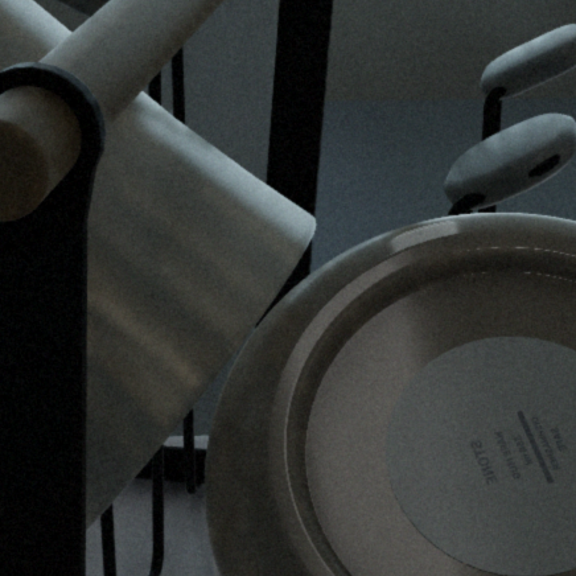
- depth of the surface at (484, 441)
Answer in cm.
- Approx. 24.9 cm.
- Say the depth of the black wire rack at (49, 132). Answer in cm.
- Approx. 22.0 cm.
- dist the surface at (202, 188) to the black wire rack at (49, 132) in cm?
- Approx. 12.4 cm.
- the depth at the surface at (50, 509) in cm?
- Approx. 25.2 cm.
- Which one's nearer, the surface at (202, 188) or the surface at (489, 439)?
- The surface at (489, 439).
- how far away is the surface at (239, 112) from the surface at (284, 377)
Answer in cm.
- Approx. 54.8 cm.
